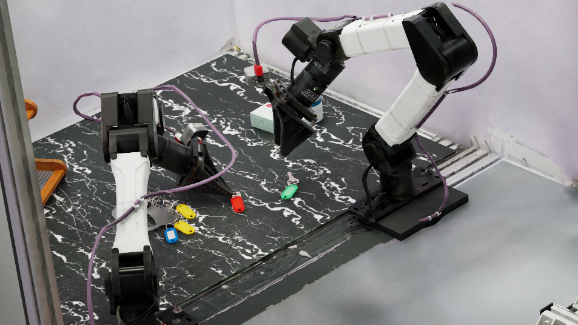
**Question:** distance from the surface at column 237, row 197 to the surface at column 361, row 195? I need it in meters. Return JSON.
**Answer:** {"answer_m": 0.24}

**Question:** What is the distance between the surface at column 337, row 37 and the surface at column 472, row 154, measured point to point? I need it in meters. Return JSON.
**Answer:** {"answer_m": 0.44}

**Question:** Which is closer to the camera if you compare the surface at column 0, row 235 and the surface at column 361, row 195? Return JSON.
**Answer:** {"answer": "surface at column 0, row 235"}

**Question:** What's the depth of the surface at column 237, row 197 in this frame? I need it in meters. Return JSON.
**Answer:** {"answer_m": 3.16}

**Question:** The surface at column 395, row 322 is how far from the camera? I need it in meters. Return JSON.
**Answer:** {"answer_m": 2.77}

